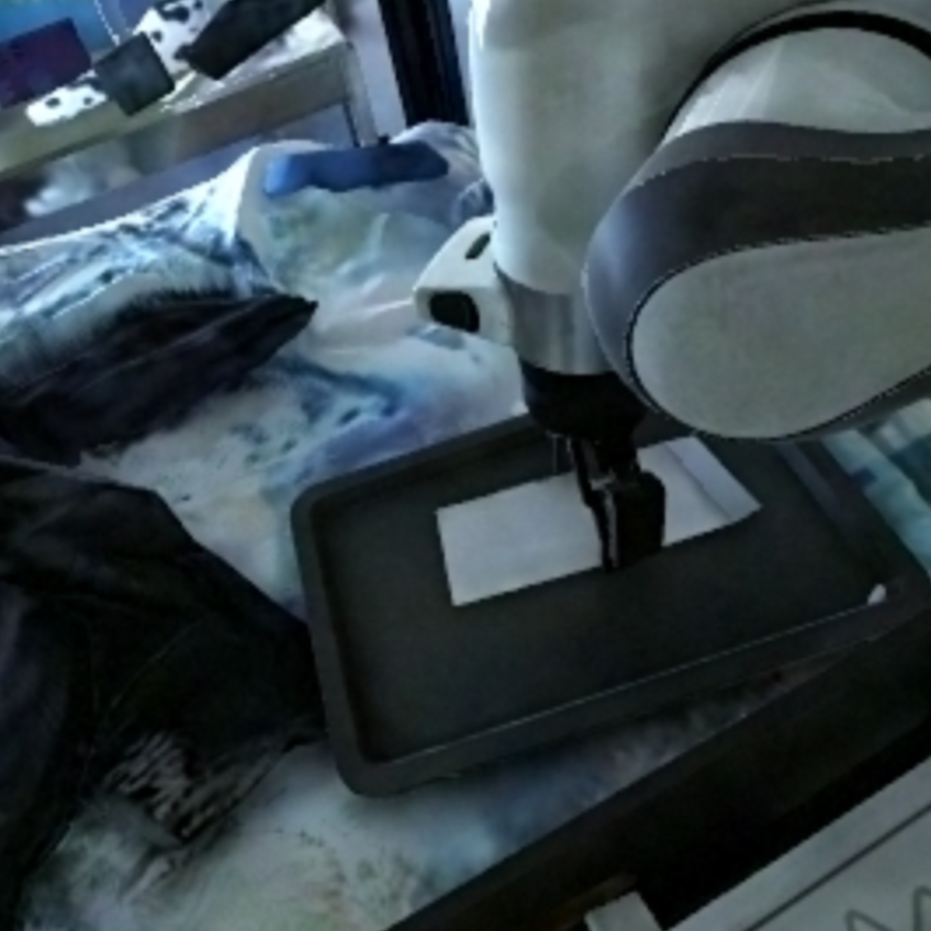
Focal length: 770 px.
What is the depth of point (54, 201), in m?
1.901
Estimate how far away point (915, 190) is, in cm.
17.3
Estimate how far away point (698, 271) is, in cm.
20.1
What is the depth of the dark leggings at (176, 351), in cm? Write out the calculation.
True size ≈ 27.9 cm
Edges: (10, 444), (280, 294)
Size in the image = √((280 − 10)² + (444 − 294)²) = 309 px
Distance = focal length × true size ÷ size in the image = 770 × 27.9 ÷ 309 = 69.5 cm
